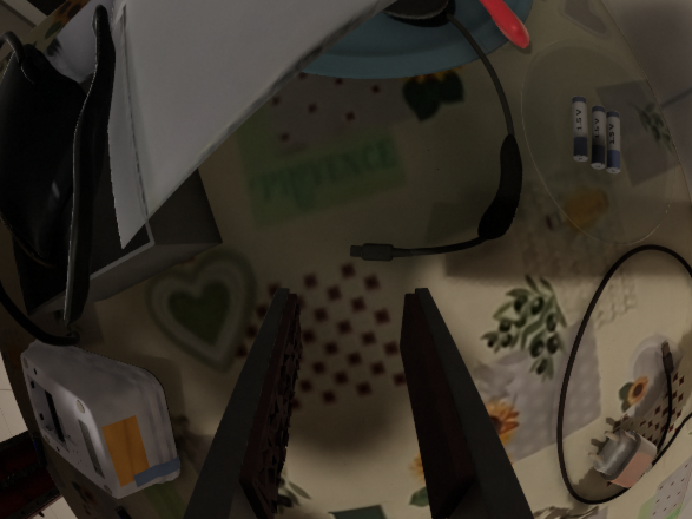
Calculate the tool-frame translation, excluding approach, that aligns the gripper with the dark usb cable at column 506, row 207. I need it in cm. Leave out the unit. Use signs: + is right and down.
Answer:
(8.0, -1.1)
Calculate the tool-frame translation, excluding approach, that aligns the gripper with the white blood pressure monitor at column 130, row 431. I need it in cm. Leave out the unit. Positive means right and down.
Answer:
(-13.3, 11.3)
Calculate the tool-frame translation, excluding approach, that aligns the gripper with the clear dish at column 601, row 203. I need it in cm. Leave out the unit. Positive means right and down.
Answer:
(15.9, -1.1)
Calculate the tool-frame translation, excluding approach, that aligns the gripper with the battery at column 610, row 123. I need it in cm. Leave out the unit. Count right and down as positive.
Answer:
(17.6, -6.2)
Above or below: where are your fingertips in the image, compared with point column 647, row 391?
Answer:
above
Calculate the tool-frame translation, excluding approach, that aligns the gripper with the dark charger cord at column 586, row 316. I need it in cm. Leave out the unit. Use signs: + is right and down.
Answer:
(14.9, 5.6)
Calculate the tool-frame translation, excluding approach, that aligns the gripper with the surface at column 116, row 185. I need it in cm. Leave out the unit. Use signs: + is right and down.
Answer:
(-9.3, -3.3)
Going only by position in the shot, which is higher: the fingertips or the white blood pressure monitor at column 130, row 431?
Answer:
the fingertips
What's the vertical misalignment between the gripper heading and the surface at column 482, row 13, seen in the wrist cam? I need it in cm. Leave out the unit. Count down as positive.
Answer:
-13.0
